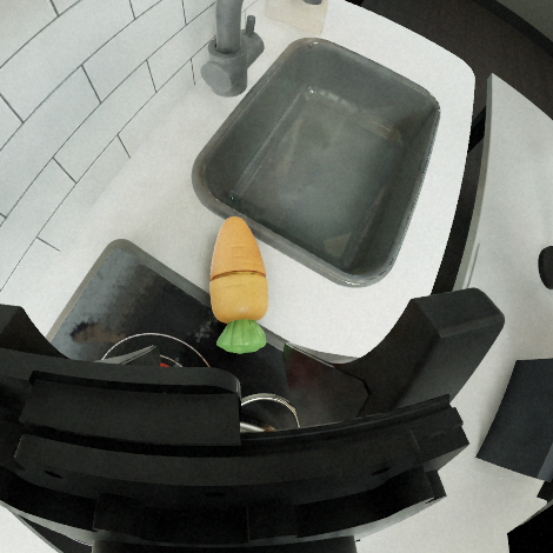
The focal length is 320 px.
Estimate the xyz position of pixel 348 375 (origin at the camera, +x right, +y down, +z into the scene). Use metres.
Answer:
(0.020, 0.028, 0.085)

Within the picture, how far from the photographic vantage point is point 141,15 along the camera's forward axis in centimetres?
14.2

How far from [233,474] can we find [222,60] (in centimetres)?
26.9

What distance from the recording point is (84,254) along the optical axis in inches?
8.57

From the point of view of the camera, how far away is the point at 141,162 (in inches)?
9.33

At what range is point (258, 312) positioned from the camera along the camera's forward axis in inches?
7.61

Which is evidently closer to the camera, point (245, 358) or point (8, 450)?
point (8, 450)

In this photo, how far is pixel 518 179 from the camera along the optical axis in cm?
43.3

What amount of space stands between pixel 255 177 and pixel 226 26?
0.497 feet

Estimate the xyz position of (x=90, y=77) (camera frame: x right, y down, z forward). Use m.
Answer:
(-0.111, -0.117, 0.142)

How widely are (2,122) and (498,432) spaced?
0.56 metres

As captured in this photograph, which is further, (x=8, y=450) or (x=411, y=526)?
(x=411, y=526)

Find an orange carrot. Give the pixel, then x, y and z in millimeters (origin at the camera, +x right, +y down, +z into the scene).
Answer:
(237, 234), at (-25, -27, 204)

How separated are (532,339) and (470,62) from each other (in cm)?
137.4

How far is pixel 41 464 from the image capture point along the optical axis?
0.086ft

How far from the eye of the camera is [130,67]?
16.7 cm

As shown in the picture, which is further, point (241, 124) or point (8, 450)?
point (241, 124)

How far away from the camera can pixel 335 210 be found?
312 millimetres
